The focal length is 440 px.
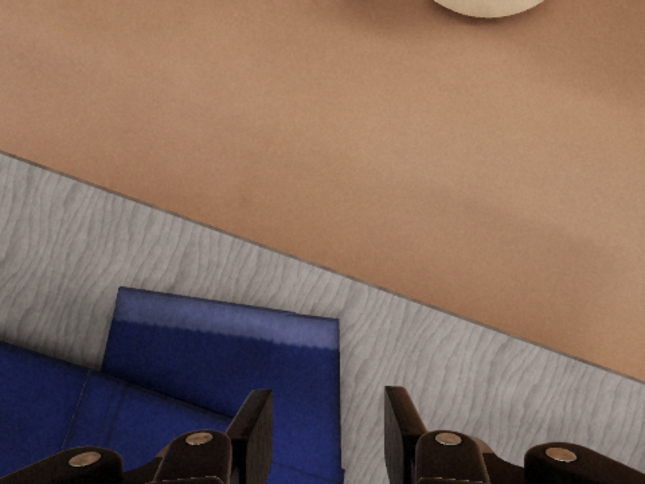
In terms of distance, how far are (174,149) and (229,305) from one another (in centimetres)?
13.2

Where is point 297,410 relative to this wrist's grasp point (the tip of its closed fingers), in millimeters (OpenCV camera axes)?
(-13, 27, 78)

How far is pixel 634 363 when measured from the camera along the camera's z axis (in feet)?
0.913

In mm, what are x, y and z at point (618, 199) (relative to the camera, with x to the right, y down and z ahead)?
(192, -27, 277)

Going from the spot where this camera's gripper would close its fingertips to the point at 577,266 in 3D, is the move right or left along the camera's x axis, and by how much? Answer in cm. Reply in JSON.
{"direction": "right", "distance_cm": 16.4}

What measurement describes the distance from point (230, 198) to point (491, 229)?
171mm

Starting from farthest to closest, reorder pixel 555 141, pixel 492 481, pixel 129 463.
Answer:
pixel 555 141 → pixel 129 463 → pixel 492 481

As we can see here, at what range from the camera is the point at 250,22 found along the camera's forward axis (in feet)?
0.930

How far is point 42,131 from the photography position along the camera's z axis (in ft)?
0.952

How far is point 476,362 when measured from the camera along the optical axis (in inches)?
8.13

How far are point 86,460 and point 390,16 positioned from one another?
28.6 centimetres

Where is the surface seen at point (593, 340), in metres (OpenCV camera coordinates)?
(0.177, 0.065, 0.279)

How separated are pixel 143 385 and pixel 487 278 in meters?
0.210

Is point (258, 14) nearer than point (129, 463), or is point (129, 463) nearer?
point (129, 463)

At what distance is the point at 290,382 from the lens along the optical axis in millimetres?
205

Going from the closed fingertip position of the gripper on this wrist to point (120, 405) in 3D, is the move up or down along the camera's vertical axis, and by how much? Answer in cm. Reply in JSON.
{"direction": "down", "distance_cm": 2.2}

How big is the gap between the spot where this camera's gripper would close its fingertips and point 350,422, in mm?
90

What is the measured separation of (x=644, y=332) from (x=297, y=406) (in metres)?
0.234

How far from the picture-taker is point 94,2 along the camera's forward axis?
0.287 m

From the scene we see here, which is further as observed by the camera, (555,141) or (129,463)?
(555,141)

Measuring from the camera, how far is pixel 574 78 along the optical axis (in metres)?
0.276

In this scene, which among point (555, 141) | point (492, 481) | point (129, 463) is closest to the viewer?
point (492, 481)

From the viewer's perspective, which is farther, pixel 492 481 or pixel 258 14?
pixel 258 14

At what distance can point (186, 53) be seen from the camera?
28.6cm

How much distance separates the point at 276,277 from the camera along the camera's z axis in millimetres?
209

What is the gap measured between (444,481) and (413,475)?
0.096ft

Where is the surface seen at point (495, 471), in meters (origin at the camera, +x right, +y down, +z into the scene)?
(0.032, 0.043, 0.080)
